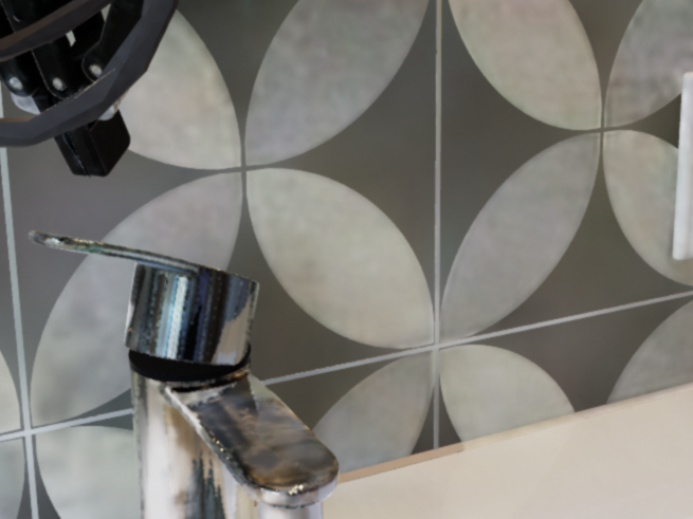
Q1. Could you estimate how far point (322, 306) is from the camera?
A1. Approximately 55.9 cm.

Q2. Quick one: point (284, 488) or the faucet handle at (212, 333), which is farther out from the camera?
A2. The faucet handle at (212, 333).

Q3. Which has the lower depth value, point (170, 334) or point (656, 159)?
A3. Point (170, 334).

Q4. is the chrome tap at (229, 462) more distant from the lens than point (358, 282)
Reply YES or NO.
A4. NO.

